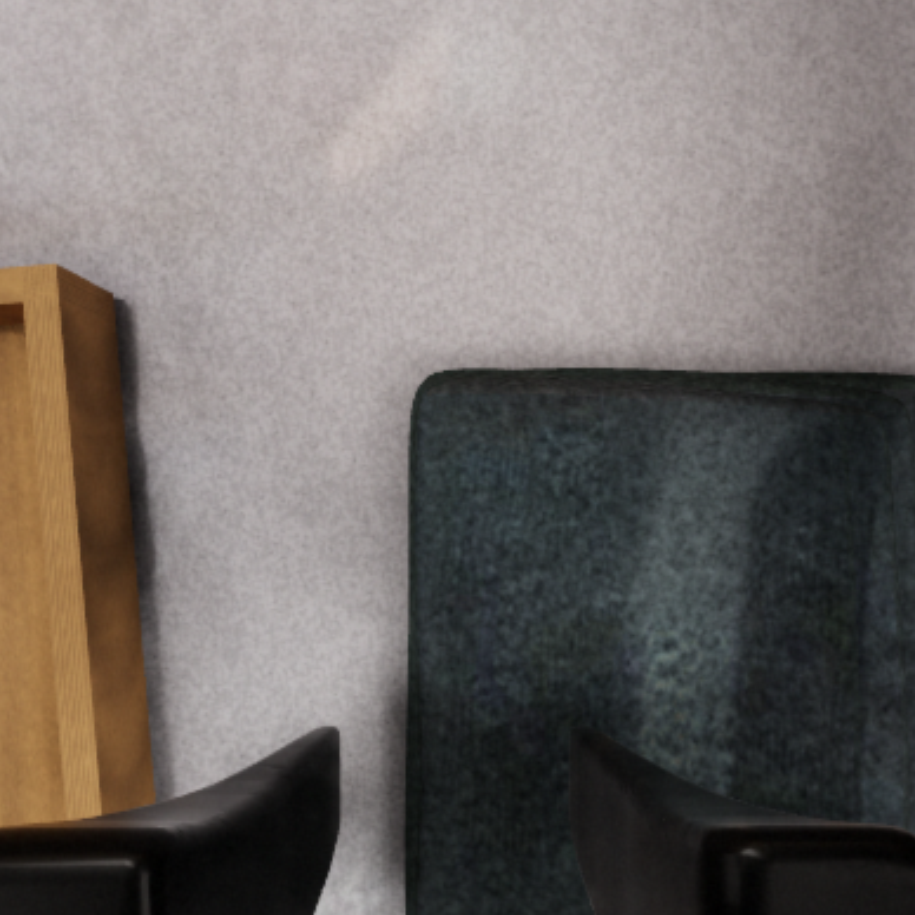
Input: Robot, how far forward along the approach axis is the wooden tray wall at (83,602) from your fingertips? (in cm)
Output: Roughly 2.4 cm
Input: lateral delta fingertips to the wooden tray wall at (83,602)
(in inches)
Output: Left by 3.2 in
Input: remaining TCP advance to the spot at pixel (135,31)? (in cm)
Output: Roughly 5.4 cm
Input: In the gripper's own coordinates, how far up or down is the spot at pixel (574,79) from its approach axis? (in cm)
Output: Up by 16.1 cm
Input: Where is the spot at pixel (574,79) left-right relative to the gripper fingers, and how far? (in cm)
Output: Right by 3.3 cm
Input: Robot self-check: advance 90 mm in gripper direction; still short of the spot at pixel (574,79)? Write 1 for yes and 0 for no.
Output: 0
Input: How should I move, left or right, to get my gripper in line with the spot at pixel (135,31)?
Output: Left
